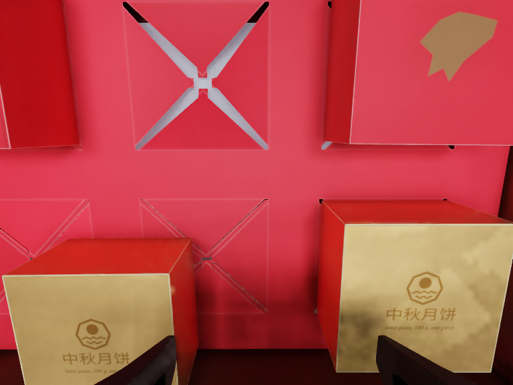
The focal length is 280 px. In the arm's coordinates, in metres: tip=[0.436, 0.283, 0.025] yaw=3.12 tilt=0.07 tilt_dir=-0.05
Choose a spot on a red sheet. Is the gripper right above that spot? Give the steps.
Red sheet: pixel (224, 242)
Where the gripper would land: (276, 275)
Error right in the image ≈ -0.035 m
Error up in the image ≈ 0.023 m
Image right, in the arm's axes = (cos(yaw), sin(yaw)) = (cos(3.12), sin(3.12)) = (-1.000, 0.022)
Image up, in the arm's axes = (-sin(yaw), cos(yaw)) = (-0.022, -1.000)
Move = error right × image right + error up × image up = -0.035 × (-1.000, 0.022) + 0.023 × (-0.022, -1.000) = (0.034, -0.024) m
New position = tip + move = (0.436, 0.283) + (0.034, -0.024) = (0.470, 0.259) m
Length of the move = √(0.034² + (-0.024)²) = 0.042 m
Lined up (within 0.02 m)? 0.042 ≥ 0.02, so no
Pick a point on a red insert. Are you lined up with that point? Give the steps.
Red insert: pixel (278, 63)
Where the gripper would land: (276, 275)
Error right in the image ≈ -0.001 m
Error up in the image ≈ 0.132 m
Image right, in the arm's axes = (cos(yaw), sin(yaw)) = (cos(3.12), sin(3.12)) = (-1.000, 0.022)
Image up, in the arm's axes = (-sin(yaw), cos(yaw)) = (-0.022, -1.000)
Move = error right × image right + error up × image up = -0.001 × (-1.000, 0.022) + 0.132 × (-0.022, -1.000) = (-0.002, -0.132) m
New position = tip + move = (0.436, 0.283) + (-0.002, -0.132) = (0.434, 0.151) m
Length of the move = √((-0.002)² + (-0.132)²) = 0.132 m
Lined up (within 0.02 m)? 0.132 ≥ 0.02, so no
